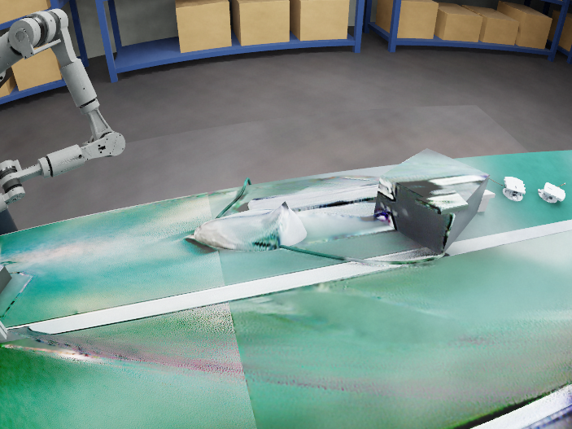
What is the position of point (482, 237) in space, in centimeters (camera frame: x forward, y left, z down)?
(101.0, -49.8, 4.8)

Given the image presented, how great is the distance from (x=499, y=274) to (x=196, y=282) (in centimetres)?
69.6

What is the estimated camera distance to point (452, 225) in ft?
2.95

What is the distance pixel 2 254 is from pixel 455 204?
1143 millimetres

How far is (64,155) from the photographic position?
945 mm

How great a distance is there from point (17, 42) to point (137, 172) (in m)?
1.81

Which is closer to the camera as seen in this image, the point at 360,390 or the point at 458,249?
the point at 360,390

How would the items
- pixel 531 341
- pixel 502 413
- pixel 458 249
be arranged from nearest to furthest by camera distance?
1. pixel 502 413
2. pixel 531 341
3. pixel 458 249

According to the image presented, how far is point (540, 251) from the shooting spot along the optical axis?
976 millimetres

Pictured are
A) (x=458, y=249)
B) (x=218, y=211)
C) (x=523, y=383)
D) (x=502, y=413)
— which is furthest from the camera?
(x=218, y=211)

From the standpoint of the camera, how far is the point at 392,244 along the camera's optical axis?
994 millimetres

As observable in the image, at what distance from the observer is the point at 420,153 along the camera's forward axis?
1.06m

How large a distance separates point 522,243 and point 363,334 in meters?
0.53

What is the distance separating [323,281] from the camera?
0.91 meters

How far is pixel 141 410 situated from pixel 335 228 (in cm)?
60.8

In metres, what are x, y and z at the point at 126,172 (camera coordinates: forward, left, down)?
(2.569, 0.996, -0.277)

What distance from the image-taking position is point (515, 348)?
761 mm

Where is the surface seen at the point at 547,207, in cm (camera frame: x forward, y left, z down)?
(111.9, -77.8, -4.3)

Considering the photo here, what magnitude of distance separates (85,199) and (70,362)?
185.0 centimetres

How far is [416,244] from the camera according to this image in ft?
3.26

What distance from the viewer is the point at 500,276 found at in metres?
0.91

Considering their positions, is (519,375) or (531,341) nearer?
(519,375)

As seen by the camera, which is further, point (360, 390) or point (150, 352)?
point (150, 352)
